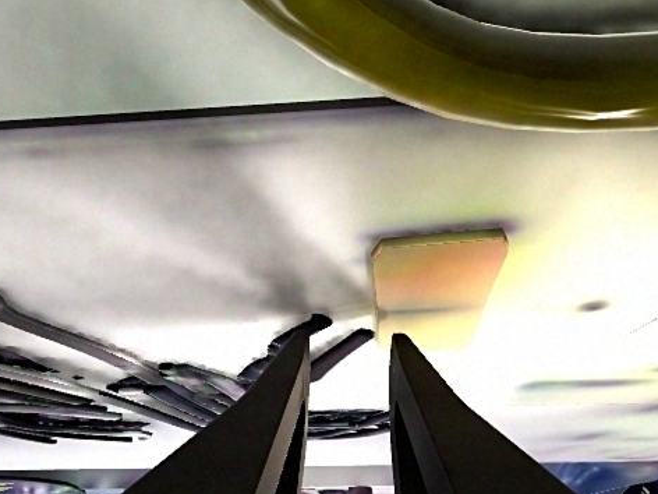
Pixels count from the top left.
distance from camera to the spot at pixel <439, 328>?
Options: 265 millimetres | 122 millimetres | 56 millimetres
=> 122 millimetres
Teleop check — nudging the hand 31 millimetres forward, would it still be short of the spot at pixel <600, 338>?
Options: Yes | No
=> No
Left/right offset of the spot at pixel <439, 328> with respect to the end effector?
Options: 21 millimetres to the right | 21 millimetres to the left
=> 21 millimetres to the right
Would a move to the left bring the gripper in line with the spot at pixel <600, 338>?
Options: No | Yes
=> No
